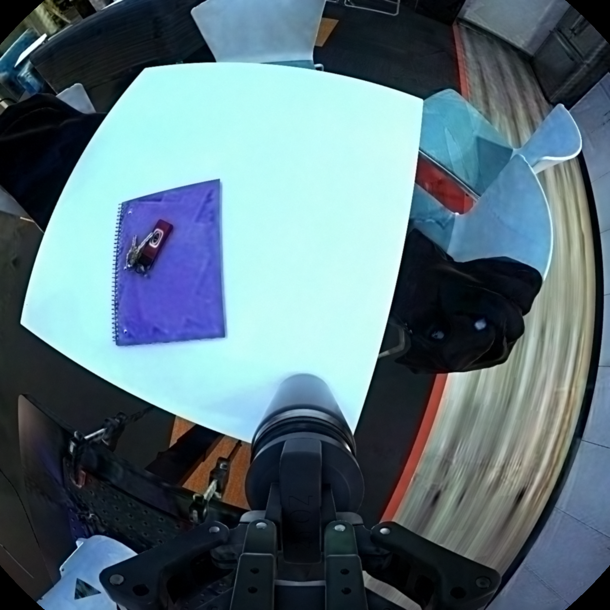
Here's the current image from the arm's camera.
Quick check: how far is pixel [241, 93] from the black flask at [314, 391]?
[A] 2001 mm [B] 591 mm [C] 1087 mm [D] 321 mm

B

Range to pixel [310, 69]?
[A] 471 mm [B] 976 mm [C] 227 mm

A

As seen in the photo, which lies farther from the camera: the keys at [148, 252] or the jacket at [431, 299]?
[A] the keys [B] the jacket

B

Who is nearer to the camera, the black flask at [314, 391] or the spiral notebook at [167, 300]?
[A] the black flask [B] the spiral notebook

A

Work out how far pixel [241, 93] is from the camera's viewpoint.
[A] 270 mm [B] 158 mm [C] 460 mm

C

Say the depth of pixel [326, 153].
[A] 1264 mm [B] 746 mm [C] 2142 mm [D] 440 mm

D

